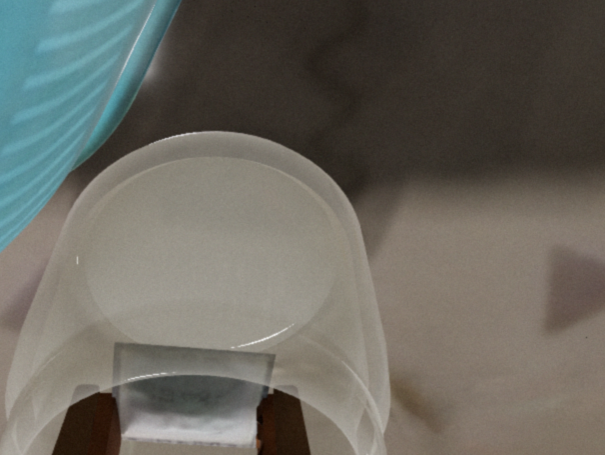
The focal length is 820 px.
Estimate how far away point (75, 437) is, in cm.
13.6
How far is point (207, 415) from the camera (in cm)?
14.4
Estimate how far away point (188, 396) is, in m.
0.140
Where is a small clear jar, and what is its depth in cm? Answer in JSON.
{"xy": [254, 267], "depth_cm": 13.1}
